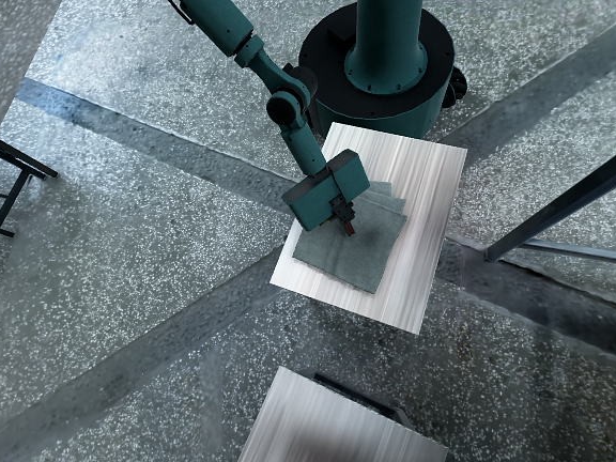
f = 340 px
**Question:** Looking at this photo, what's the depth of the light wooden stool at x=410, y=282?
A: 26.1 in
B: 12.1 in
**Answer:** A

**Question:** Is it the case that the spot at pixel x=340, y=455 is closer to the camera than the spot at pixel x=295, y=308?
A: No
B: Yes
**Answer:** B

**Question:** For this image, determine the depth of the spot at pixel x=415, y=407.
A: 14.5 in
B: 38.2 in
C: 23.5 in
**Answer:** B

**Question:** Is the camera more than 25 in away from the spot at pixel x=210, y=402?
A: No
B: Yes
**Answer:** B

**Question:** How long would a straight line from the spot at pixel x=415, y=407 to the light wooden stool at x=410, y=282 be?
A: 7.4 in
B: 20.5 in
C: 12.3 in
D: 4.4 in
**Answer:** B

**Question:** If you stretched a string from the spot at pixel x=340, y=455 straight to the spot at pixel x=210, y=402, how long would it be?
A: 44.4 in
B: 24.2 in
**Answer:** B

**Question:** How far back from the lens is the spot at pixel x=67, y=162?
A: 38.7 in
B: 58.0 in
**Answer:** B

